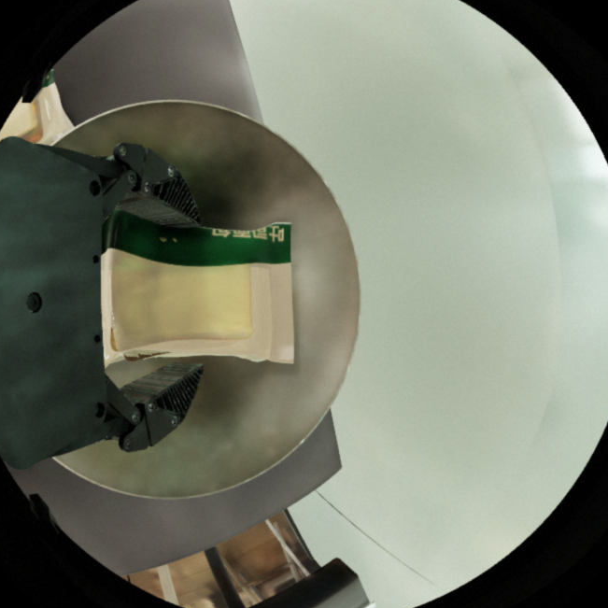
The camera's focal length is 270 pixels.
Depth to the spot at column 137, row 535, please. Approx. 0.229 metres
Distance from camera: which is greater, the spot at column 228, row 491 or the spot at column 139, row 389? The spot at column 228, row 491
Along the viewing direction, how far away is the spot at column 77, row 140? Approx. 0.114 metres
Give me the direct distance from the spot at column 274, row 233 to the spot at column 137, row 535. Approx. 0.431 metres
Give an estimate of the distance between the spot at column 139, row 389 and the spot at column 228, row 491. Approx. 0.283 metres
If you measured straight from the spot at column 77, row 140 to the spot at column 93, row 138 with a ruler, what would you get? Approx. 0.013 metres
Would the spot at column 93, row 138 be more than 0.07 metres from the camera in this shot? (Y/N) Y
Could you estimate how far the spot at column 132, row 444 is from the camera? Approx. 0.092 metres
